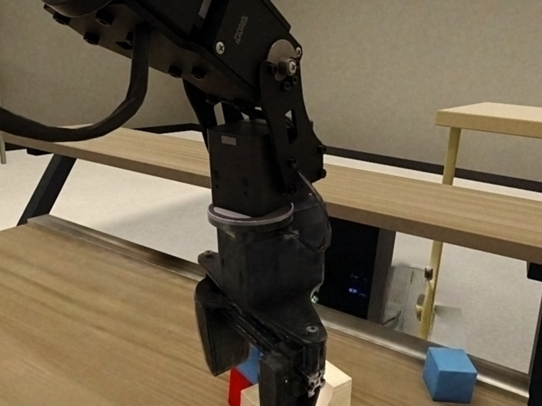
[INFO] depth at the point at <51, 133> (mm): 117
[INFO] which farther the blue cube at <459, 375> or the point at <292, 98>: blue cube at <459, 375>
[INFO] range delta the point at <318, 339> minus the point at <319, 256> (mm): -39
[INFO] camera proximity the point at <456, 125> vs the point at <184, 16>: point at <184, 16>
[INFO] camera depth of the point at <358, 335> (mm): 418
